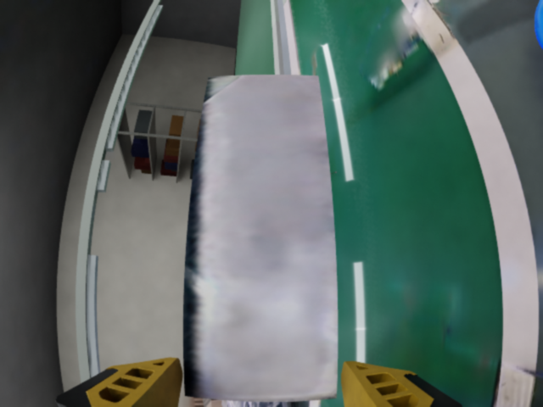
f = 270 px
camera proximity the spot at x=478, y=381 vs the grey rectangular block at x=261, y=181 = The grey rectangular block at x=261, y=181
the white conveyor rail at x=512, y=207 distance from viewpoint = 17.6 cm
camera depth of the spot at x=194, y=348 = 11.8 cm
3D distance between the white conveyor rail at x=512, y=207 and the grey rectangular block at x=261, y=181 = 23.1 cm
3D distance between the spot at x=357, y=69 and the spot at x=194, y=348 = 48.8 cm
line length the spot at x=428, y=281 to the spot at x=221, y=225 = 26.4 cm
